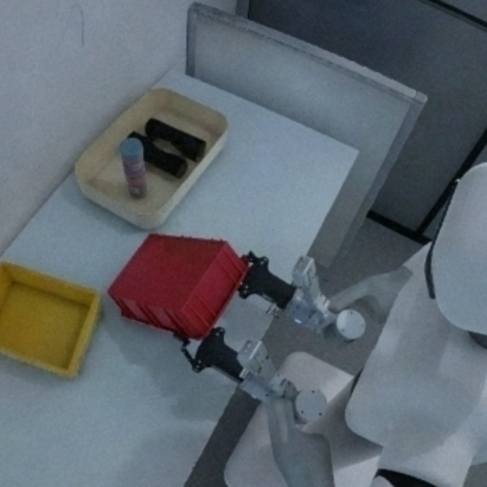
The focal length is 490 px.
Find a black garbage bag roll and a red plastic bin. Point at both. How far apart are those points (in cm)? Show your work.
Black garbage bag roll: at (156, 128), depth: about 116.1 cm
Red plastic bin: at (191, 267), depth: about 84.3 cm
Gap in the image plane: about 36.0 cm
Depth gap = 116.1 - 84.3 = 31.8 cm
Distance = sqrt(gap in the image plane^2 + depth gap^2) = sqrt(36.0^2 + 31.8^2) = 48.0 cm
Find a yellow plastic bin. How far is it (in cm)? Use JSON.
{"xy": [34, 302], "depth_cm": 91.4}
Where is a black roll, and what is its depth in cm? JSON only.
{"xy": [173, 163], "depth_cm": 110.7}
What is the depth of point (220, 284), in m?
0.845
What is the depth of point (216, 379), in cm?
91.5
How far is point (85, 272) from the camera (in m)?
0.979
